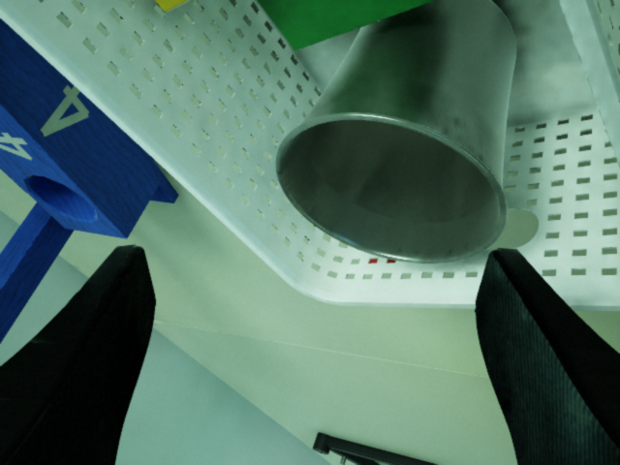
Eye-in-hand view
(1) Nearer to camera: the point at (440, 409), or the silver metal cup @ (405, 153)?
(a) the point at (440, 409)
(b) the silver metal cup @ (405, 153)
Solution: b
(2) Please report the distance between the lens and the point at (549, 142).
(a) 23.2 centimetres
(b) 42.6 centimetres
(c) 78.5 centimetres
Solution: a
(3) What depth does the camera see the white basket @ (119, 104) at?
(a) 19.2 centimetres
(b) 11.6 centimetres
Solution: a
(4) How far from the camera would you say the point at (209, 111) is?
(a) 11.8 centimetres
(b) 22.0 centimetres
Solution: b
